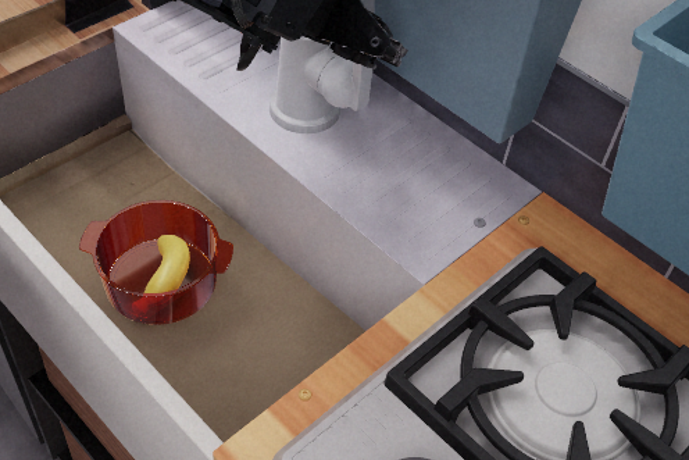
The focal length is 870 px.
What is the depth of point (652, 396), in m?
0.461
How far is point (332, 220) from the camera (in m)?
0.559
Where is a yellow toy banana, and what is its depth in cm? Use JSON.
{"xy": [178, 250], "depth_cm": 61.8}
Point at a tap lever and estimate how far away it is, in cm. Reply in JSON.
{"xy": [352, 78], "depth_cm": 54.3}
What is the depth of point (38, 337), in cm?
63.4
